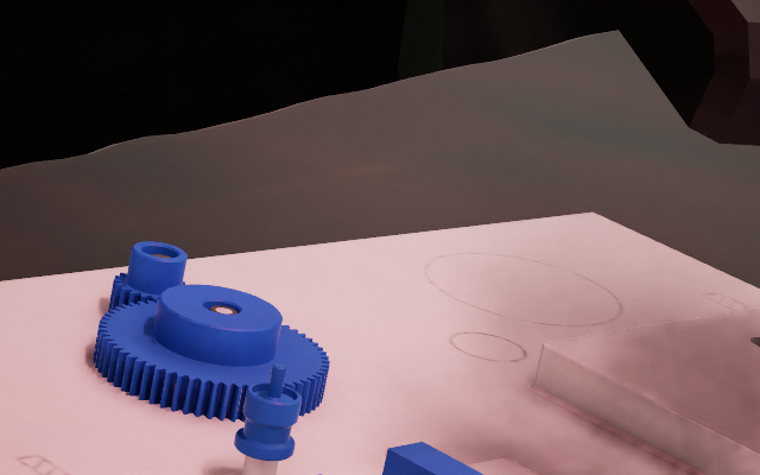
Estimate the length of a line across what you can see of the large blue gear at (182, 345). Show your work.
Actual span ≈ 6.2 cm
Edges: (98, 329), (327, 375)
Span in the image = √((327 - 98)² + (375 - 329)²) = 234 px
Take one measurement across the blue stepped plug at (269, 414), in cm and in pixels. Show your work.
Actual span ≈ 2.4 cm
Edges: (261, 459), (280, 363)
Span in the image = √((280 - 261)² + (459 - 363)²) = 98 px
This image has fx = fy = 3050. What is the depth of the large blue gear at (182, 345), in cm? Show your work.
Distance = focal length × actual span / span in the image = 3050 × 6.2 / 234 = 80.8 cm
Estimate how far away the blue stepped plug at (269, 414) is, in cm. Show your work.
Distance = focal length × actual span / span in the image = 3050 × 2.4 / 98 = 74.7 cm
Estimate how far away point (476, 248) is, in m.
0.970
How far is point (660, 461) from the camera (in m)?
0.820
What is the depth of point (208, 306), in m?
0.813
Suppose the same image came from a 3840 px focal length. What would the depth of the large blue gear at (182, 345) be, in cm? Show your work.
Distance = focal length × actual span / span in the image = 3840 × 6.2 / 234 = 101.7 cm
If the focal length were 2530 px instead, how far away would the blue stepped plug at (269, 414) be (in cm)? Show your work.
Distance = focal length × actual span / span in the image = 2530 × 2.4 / 98 = 62.0 cm
